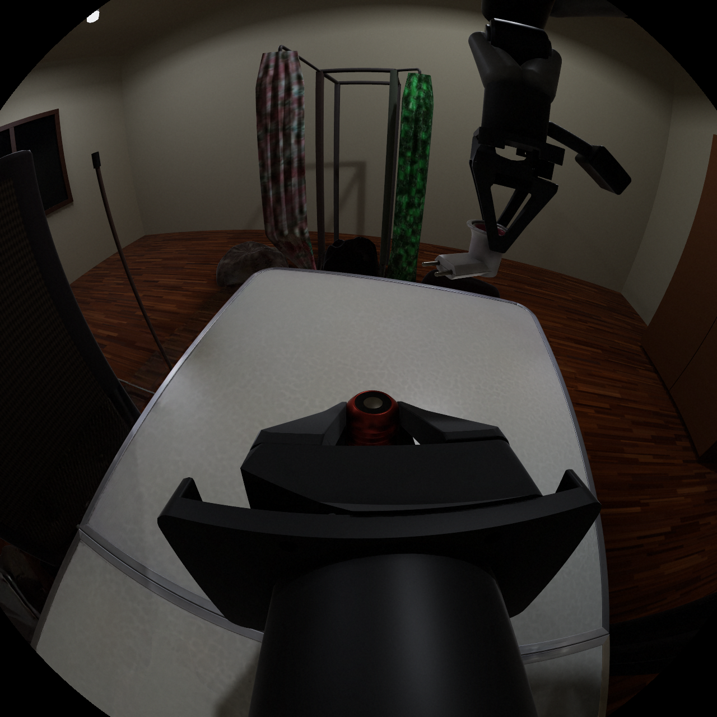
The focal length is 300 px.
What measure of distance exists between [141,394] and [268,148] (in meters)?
1.272

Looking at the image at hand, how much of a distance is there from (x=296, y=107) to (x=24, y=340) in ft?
3.755

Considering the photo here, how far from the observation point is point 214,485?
0.910ft

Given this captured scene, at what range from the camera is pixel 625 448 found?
102.7cm

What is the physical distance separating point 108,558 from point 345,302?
527 mm

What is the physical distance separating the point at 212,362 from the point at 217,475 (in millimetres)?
187

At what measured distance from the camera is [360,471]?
66mm

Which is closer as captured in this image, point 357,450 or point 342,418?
point 357,450

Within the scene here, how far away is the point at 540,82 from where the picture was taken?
127 millimetres

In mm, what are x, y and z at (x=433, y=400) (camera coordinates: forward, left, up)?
(376, -96, -54)

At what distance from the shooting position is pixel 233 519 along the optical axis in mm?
49

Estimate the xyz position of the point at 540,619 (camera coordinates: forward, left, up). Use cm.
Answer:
(17.1, -17.5, -25.1)

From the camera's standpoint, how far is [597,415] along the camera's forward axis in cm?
119.3

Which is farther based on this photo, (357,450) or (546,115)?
(546,115)

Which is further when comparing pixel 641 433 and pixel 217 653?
pixel 641 433

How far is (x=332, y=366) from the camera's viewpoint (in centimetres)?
41.6

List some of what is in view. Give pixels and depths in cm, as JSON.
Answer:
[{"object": "white plug adapter", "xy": [488, 266], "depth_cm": 25.0}]

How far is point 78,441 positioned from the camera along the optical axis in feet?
1.241
